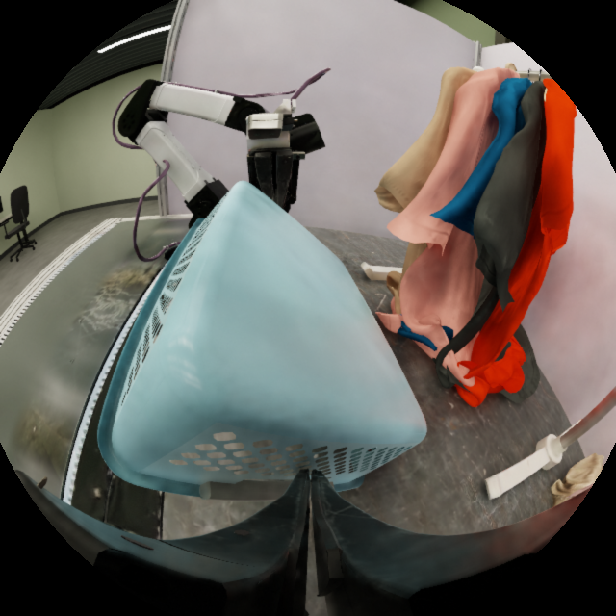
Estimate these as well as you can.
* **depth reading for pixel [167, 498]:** 14 centimetres
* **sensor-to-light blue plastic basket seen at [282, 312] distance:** 10 centimetres
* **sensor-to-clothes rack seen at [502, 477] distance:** 15 centimetres
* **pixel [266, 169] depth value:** 27 centimetres
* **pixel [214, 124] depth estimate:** 52 centimetres
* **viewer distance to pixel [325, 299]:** 15 centimetres
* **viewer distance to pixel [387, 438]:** 10 centimetres
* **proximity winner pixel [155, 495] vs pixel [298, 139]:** Pixel [155, 495]
